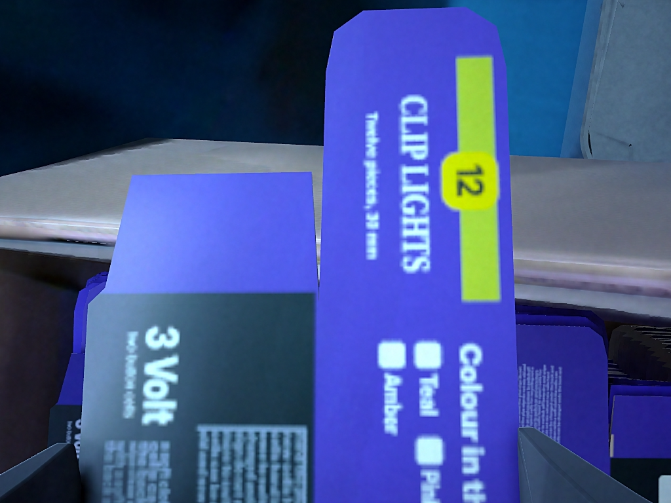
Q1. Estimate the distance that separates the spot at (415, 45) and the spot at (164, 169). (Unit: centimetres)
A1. 21.7 cm

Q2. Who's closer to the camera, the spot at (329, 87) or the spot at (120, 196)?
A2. the spot at (329, 87)

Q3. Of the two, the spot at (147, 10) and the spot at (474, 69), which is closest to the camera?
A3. the spot at (474, 69)

